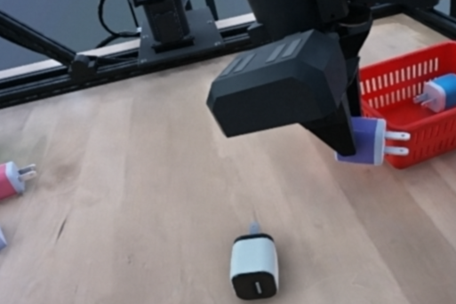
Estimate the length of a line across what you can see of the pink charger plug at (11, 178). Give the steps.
Real size ≈ 3.1 cm
Opposite edges: (7, 163), (16, 193)
Apparent size = sqrt((16 - 7)^2 + (193 - 163)^2) = 31 px
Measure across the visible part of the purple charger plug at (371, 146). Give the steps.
Real size ≈ 3.2 cm
Opposite edges: (370, 164), (375, 118)
Apparent size = sqrt((375 - 370)^2 + (164 - 118)^2) = 46 px
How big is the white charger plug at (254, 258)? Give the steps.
Real size ≈ 5.2 cm
Opposite edges: (254, 222), (254, 299)
Apparent size = 299 - 222 = 77 px
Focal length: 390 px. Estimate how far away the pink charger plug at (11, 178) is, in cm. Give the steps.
Depth = focal length * real size / apparent size = 390 * 3.1 / 31 = 39.0 cm
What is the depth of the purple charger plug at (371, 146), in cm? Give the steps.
Depth = focal length * real size / apparent size = 390 * 3.2 / 46 = 27.1 cm
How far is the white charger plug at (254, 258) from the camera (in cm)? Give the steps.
Depth = focal length * real size / apparent size = 390 * 5.2 / 77 = 26.3 cm
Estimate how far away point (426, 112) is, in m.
0.402
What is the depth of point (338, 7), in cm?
20.3
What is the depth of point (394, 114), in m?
0.408
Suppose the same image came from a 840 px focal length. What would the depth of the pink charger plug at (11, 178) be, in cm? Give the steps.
Depth = focal length * real size / apparent size = 840 * 3.1 / 31 = 84.0 cm
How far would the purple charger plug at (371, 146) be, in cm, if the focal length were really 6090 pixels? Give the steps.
Depth = focal length * real size / apparent size = 6090 * 3.2 / 46 = 423.7 cm
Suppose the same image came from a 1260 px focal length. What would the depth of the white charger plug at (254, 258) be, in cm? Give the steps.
Depth = focal length * real size / apparent size = 1260 * 5.2 / 77 = 85.1 cm
